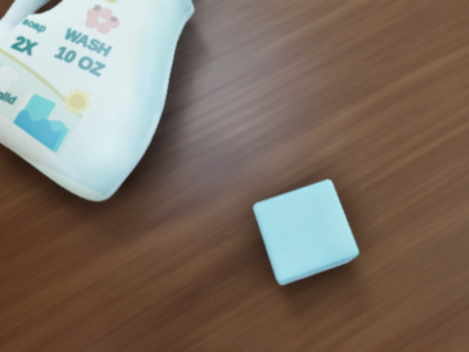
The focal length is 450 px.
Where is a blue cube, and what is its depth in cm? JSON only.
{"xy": [308, 245], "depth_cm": 12.4}
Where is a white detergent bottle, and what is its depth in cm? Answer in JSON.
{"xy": [65, 98], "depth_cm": 13.0}
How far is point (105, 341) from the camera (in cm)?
14.1
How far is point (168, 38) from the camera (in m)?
0.146
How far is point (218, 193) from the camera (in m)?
0.152
